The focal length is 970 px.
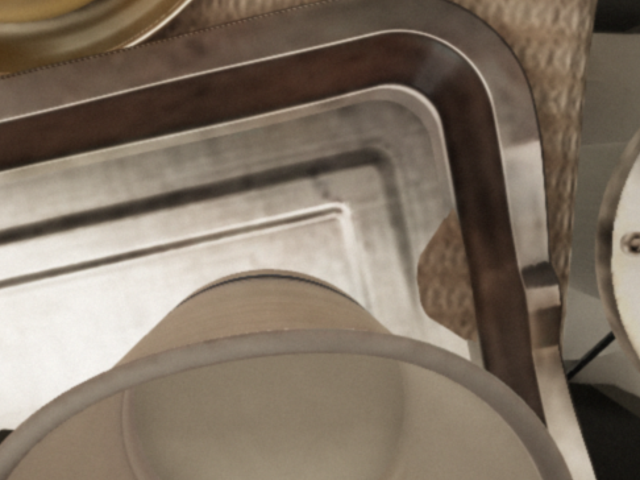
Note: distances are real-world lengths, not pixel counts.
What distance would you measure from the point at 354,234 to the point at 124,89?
0.249 feet

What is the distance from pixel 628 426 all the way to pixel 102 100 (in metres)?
0.699

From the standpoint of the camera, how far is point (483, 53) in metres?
0.264

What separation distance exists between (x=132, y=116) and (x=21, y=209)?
0.138 feet

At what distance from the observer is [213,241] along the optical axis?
0.278 metres

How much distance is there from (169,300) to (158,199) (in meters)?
0.029

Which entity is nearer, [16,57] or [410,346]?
[410,346]

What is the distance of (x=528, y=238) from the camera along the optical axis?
0.881ft

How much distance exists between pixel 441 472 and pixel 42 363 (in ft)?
0.497

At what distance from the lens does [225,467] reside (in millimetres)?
191

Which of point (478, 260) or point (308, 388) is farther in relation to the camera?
point (478, 260)

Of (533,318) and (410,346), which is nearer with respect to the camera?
(410,346)

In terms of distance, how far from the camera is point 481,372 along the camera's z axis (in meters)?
0.108

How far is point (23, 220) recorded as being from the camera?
0.275m

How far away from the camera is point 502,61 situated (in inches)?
10.40

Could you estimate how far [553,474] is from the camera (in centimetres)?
11.0

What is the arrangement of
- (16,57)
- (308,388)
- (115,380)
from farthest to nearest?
(16,57), (308,388), (115,380)

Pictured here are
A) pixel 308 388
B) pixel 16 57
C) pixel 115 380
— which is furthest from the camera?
pixel 16 57

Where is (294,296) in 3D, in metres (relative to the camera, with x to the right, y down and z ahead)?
(-0.004, 0.009, 0.150)

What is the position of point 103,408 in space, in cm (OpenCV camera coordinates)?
(-3.7, 2.8, 16.3)

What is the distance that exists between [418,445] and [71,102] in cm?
13.9

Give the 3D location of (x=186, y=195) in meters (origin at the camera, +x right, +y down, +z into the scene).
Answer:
(-0.038, -0.013, 0.276)

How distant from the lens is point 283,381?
0.619ft
